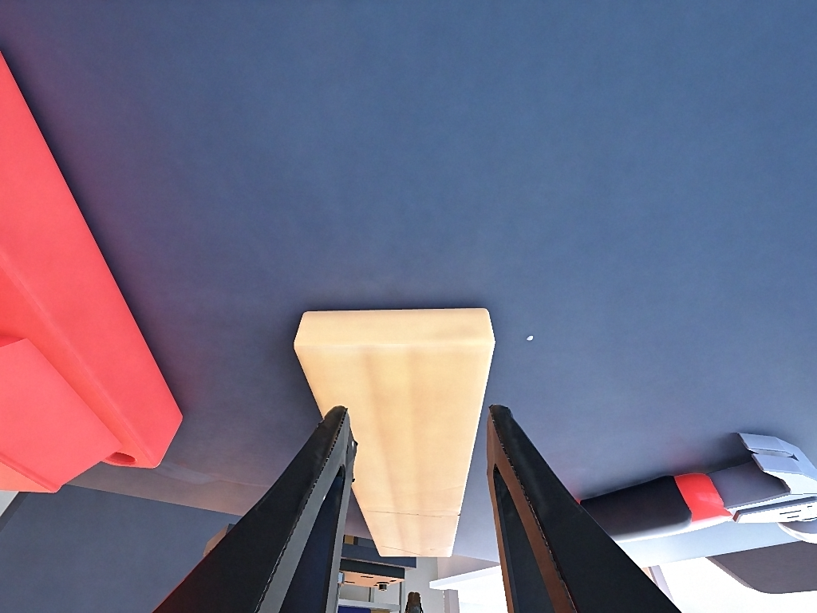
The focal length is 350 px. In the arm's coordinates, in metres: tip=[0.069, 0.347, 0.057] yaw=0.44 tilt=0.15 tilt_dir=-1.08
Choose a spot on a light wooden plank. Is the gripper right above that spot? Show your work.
Light wooden plank: at (412, 369)
Where the gripper would land: (417, 364)
Offset right in the picture ≈ -0.001 m
Offset up in the picture ≈ -0.003 m
Picture right, in the arm's axes = (cos(yaw), sin(yaw)) = (cos(0.44), sin(0.44)) = (0.905, 0.426)
Picture up, in the arm's axes = (-sin(yaw), cos(yaw)) = (-0.426, 0.905)
Move = offset right × picture right + offset up × picture up = -0.001 × (0.905, 0.426) + (-0.003) × (-0.426, 0.905) = (0.000, -0.003) m
New position = tip + move = (0.069, 0.347) + (0.000, -0.003) = (0.069, 0.344) m
Distance to move = √(0.000² + (-0.003)²) = 0.003 m
Lined up (within 0.02 m)? 0.003 < 0.02, so yes
